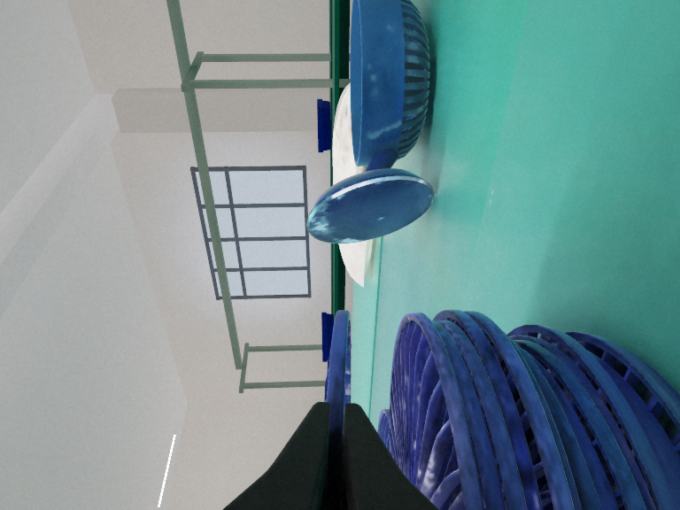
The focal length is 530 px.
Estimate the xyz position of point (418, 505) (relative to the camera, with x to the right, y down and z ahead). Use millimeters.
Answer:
(10, 32, 68)

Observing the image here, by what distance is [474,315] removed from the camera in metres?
0.162

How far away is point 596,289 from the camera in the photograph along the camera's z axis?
0.566ft

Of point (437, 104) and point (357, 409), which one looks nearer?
point (357, 409)

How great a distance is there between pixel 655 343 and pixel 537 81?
121 mm

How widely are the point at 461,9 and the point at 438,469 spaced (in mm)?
284

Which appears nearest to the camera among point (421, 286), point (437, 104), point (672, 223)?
point (672, 223)

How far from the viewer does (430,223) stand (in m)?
0.432

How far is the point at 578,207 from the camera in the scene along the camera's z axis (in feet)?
0.601

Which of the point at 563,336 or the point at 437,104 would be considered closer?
the point at 563,336

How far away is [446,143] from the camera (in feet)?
1.222

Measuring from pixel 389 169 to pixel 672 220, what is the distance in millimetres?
260

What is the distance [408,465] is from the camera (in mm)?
177

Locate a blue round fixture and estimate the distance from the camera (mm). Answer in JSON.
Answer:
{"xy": [374, 204], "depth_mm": 402}

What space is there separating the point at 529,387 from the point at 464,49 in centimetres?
25.4

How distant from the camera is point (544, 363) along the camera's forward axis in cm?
15.0

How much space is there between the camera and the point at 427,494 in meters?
0.153

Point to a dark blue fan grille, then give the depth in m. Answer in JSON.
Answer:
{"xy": [466, 324], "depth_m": 0.157}

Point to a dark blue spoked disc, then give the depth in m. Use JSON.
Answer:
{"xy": [410, 451], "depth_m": 0.173}

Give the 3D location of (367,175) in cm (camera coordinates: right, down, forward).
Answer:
(2.0, -5.6, 37.5)
